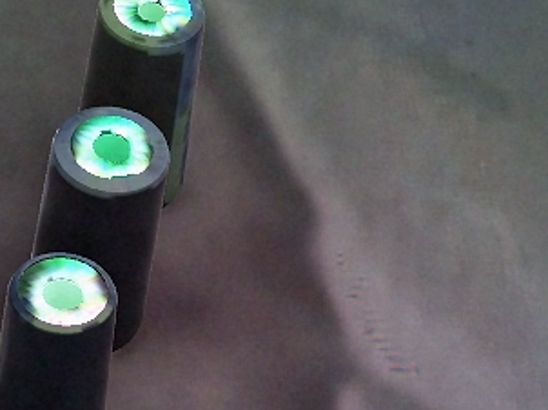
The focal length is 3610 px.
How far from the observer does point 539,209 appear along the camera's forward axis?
5.681 feet

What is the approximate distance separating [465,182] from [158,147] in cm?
21.7

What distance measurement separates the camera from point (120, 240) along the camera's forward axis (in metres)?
1.578

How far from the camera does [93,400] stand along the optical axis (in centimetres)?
153.4

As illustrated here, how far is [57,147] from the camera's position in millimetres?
1566

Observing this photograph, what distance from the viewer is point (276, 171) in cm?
173.1

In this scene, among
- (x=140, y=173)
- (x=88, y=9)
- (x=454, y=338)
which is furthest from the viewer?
(x=88, y=9)

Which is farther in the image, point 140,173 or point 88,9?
point 88,9

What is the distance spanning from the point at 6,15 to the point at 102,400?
0.980ft

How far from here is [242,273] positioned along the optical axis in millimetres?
1685

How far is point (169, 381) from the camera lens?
1635mm

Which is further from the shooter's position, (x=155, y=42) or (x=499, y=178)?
(x=499, y=178)

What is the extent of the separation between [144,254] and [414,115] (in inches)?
8.54

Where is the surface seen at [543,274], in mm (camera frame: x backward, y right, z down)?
(-1704, 127, 33)

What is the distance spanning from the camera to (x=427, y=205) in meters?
1.722

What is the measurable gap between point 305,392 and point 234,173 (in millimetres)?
136

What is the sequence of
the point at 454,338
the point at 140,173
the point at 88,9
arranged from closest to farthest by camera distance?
the point at 140,173
the point at 454,338
the point at 88,9

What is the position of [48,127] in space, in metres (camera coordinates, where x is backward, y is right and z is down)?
(-1.731, -0.109, -0.037)

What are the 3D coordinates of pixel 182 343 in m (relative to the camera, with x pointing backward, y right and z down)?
(-1.651, -0.042, 0.064)

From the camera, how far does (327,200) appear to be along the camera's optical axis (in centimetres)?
172.1

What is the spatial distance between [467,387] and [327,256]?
98 mm

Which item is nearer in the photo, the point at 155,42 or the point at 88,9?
the point at 155,42

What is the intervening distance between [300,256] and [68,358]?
0.219 meters
